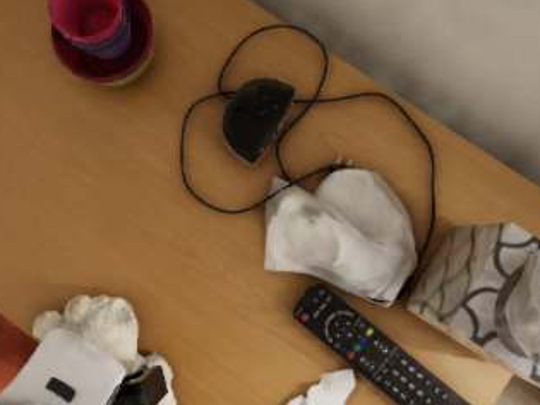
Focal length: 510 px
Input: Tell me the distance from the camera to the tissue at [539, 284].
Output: Depth: 452 millimeters.
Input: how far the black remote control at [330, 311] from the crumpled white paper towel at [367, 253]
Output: It comes to 78 millimeters.
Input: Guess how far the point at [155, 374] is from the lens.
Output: I'd estimate 472 millimeters.
